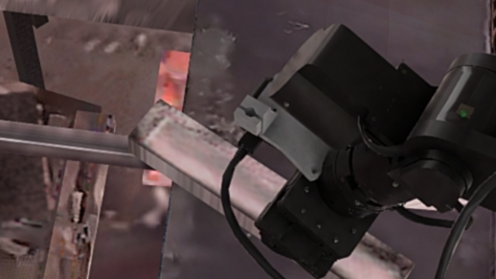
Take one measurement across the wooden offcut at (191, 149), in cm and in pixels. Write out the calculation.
Actual size ≈ 5.4 cm
Edge pixels: (172, 180), (206, 128)
Size in pixels = sqrt((206 - 172)^2 + (180 - 128)^2) = 62 px
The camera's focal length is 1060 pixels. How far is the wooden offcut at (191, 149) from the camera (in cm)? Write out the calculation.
Distance = focal length * actual size / size in pixels = 1060 * 5.4 / 62 = 92.3 cm
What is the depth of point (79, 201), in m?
1.22
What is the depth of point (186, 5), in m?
1.06
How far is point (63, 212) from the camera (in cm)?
121.4
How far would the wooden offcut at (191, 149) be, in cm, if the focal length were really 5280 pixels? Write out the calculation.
Distance = focal length * actual size / size in pixels = 5280 * 5.4 / 62 = 459.9 cm
